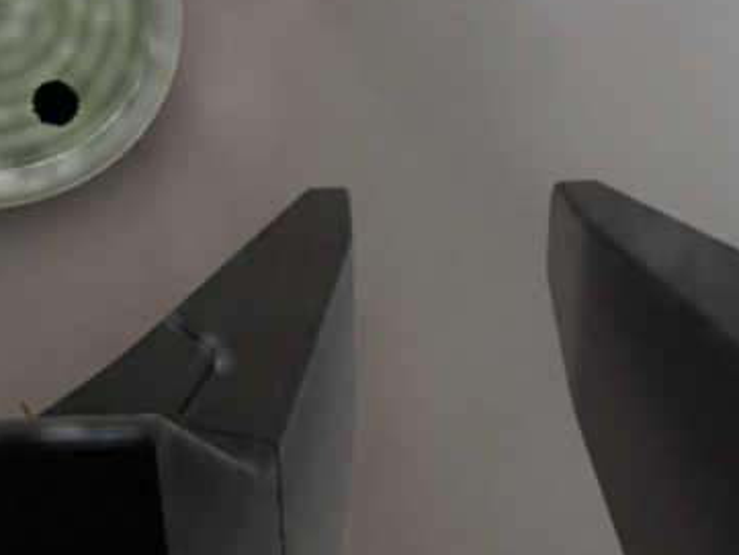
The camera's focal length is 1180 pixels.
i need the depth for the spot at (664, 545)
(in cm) 9 centimetres, roughly.
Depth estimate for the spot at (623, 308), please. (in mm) Depth: 90 millimetres.
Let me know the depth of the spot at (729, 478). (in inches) Approximately 3 inches.
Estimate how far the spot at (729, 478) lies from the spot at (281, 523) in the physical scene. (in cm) It comes to 3 centimetres.
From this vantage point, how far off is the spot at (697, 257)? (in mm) Maybe 88 millimetres.
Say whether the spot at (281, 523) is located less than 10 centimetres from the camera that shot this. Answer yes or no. Yes.
